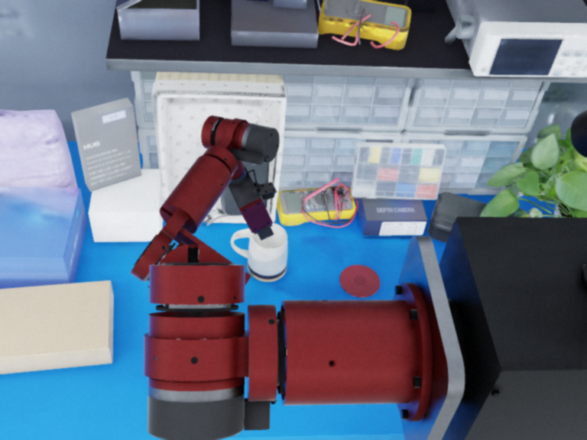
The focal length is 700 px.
> what is distance of the clear parts box located at (389, 178) to the camera
Options: 2.3 meters | 1.6 meters
1.6 meters
> Please tell me the depth of the white mug located at (275, 266) as seen from the camera.
Options: 3.3 meters | 5.0 meters | 1.4 meters | 2.2 meters
1.4 meters
> Along the viewing direction, how far away is the tan cardboard box located at (58, 329)?
Options: 5.0 meters | 10.0 meters | 1.3 meters | 2.5 meters
1.3 meters
> please estimate depth for the yellow multimeter located at (287, 215)
Options: 2.9 meters | 1.5 meters | 9.8 meters | 5.3 meters
1.5 meters
> Guess how far the yellow meter located at (395, 31) is from the lens.
Options: 1.2 meters | 0.6 meters | 2.6 meters | 0.3 meters
1.2 meters
